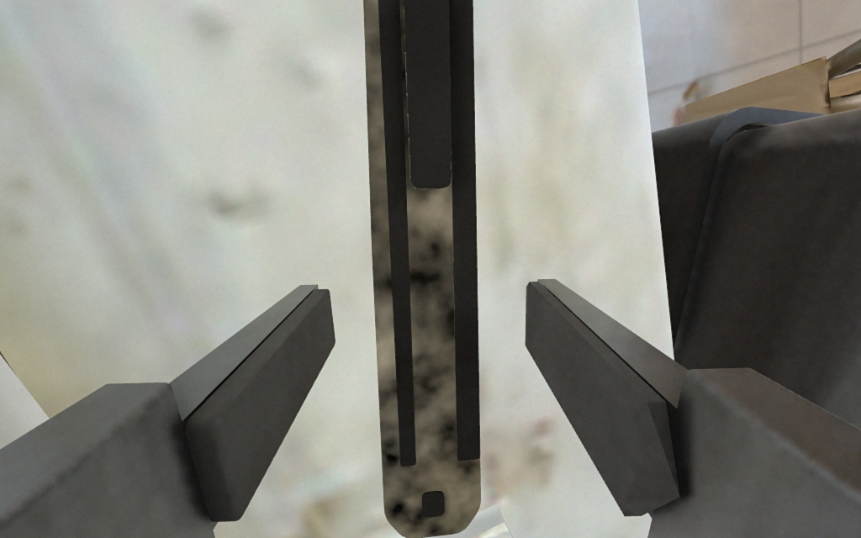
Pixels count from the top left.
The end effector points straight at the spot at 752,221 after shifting 0.142 m to the right and 0.012 m up.
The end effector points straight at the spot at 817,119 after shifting 0.152 m to the right and 0.052 m up.
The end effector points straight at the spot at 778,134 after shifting 0.147 m to the right and 0.048 m up.
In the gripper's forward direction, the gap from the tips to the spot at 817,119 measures 0.065 m.
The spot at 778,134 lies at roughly 0.135 m from the camera.
